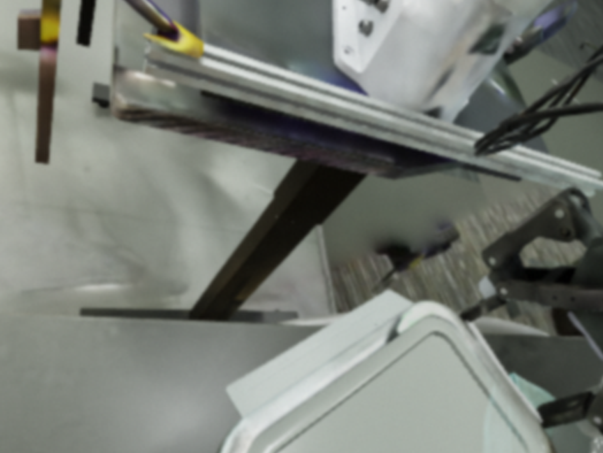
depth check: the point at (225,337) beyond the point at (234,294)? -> No.
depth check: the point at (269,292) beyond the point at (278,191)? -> Yes.
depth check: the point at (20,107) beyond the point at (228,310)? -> Yes.
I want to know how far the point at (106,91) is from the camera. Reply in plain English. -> The point at (106,91) has a depth from the camera of 57.5 inches.
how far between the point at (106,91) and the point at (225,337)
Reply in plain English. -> A string stretched from the point at (106,91) to the point at (225,337) would measure 52.2 inches.
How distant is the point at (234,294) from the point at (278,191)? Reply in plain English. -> In the real scene, the point at (278,191) and the point at (234,294) are separated by 13.3 inches, point to point.
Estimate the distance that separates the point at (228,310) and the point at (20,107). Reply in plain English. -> The vector from the point at (228,310) to the point at (20,107) has a length of 33.0 inches.
